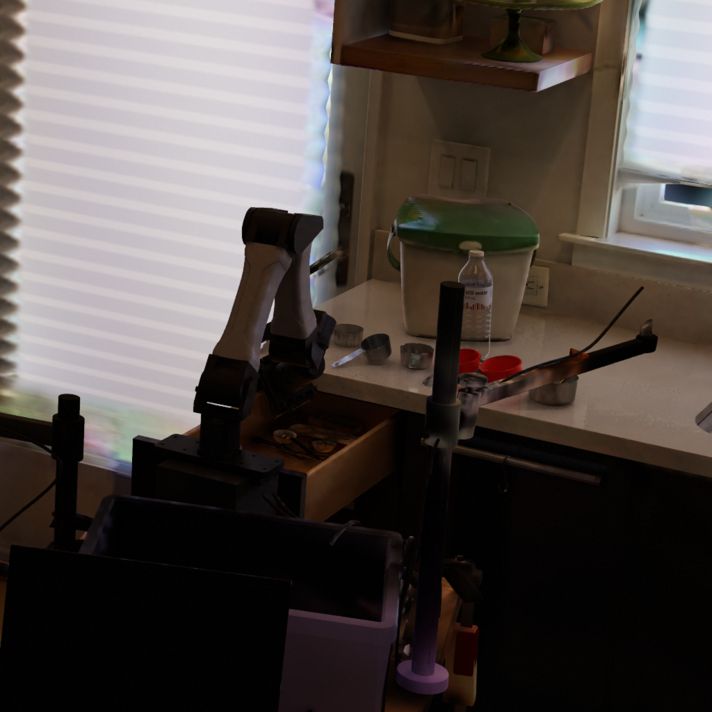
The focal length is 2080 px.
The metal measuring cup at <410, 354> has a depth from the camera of 3.7 m.
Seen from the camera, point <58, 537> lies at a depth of 2.9 m.
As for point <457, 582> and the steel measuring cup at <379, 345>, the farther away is the steel measuring cup at <379, 345>.
